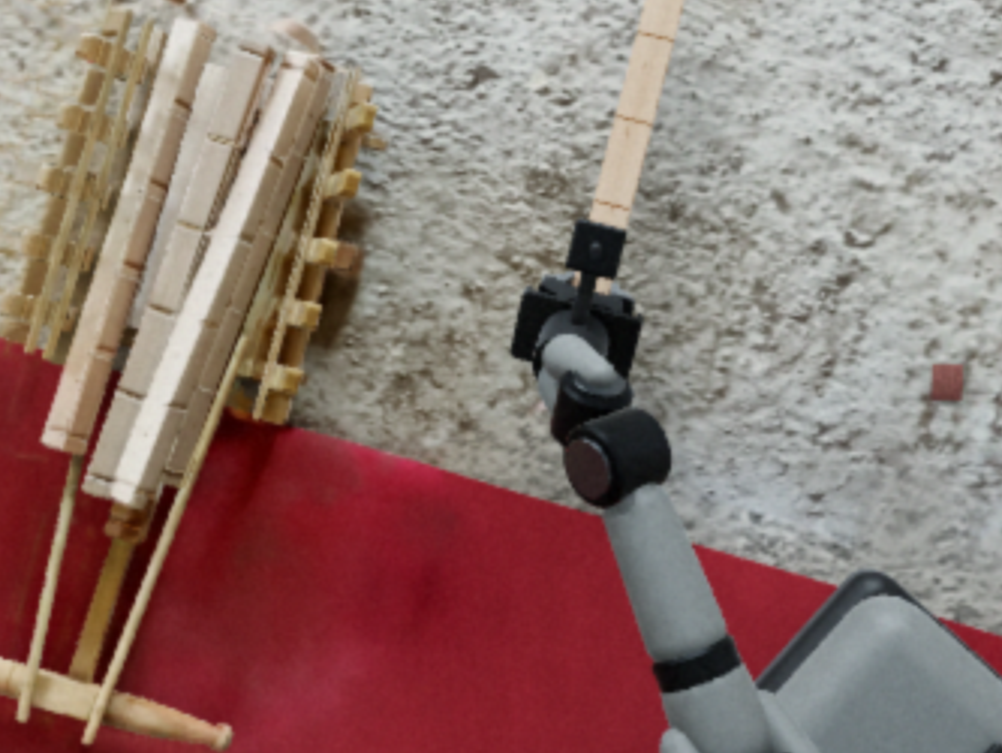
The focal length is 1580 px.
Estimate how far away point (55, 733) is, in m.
1.463
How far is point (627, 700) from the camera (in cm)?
143.0
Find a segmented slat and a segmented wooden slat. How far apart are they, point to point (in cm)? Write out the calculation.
Segmented slat: pixel (157, 438), depth ~ 137.2 cm
Segmented wooden slat: pixel (630, 121), depth ~ 140.3 cm
Offset in the image plane ~ 49.6 cm
Depth offset = 140.3 - 137.2 = 3.1 cm
Distance = sqrt(offset in the image plane**2 + depth offset**2) = sqrt(49.6**2 + 3.1**2) = 49.7 cm
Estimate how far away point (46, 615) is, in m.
1.406
